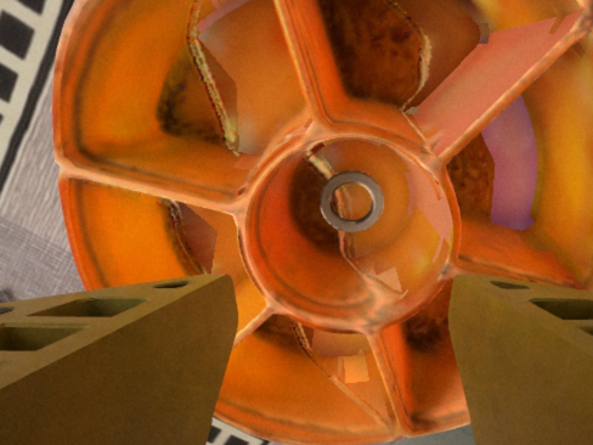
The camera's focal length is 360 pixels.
Q1. Please report the distance between the fingertips and the large washer.
A1. Approximately 9.4 cm

Q2. Would the gripper still be short of the surface at (353, 57) after advancing 4.4 cm in the direction it points? True or false?
A2. True

Q3. What distance is the surface at (147, 164) from the robot's fingertips?
A3. Approximately 9.4 cm

Q4. Find the gripper displacement, left-right and up-down in the camera view, that aligns it with the surface at (353, 57).
A4. Right: 0.3 cm, up: 4.6 cm

